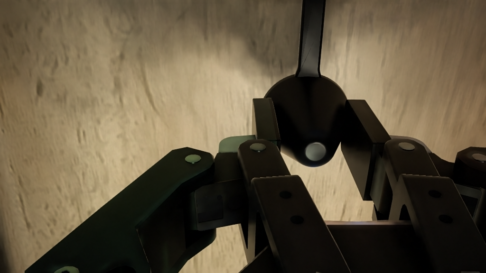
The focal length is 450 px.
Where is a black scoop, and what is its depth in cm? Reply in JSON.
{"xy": [318, 134], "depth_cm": 15.2}
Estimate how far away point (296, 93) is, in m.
0.165
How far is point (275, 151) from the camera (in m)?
0.126
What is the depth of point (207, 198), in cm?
12.2
